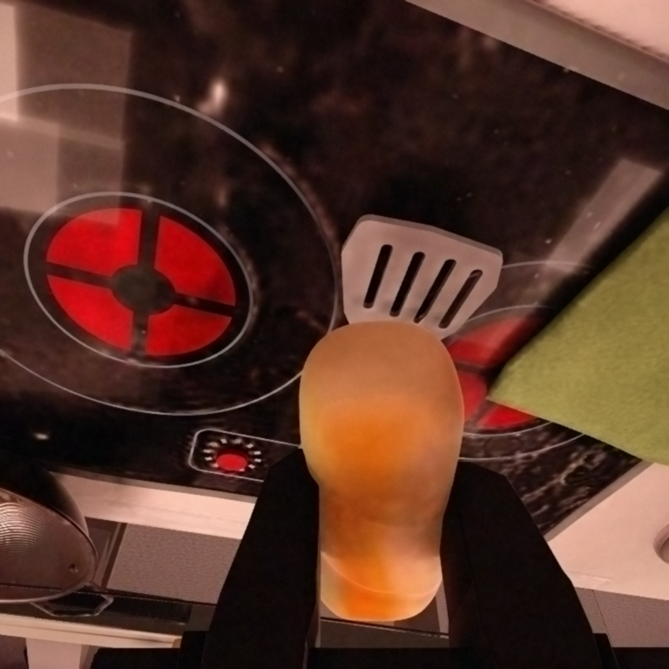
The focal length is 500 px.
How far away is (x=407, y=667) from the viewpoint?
83 millimetres

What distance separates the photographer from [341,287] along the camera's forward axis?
137 mm

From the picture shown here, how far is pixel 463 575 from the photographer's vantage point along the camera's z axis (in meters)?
0.09

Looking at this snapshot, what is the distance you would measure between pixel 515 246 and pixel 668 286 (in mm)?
41

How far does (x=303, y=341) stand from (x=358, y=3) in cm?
8.7

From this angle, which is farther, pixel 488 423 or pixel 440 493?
pixel 488 423

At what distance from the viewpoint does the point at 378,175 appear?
0.12m

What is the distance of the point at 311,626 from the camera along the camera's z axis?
0.08 m

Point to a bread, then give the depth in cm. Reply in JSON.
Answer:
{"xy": [360, 392], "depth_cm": 7.7}

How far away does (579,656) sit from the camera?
0.07 meters

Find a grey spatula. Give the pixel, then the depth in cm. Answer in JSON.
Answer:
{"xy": [361, 267], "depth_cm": 12.0}

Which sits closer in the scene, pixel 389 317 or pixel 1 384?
pixel 389 317

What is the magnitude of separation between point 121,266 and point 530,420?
0.466 feet

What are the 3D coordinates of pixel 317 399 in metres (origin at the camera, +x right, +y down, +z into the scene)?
(-0.003, 0.011, 0.081)

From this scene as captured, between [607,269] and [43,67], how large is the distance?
0.443 feet

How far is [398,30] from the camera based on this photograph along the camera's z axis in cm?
9.5

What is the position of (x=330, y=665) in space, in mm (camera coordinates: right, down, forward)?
(-1, 55, 83)

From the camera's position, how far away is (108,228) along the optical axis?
0.12 metres

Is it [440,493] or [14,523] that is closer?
[440,493]
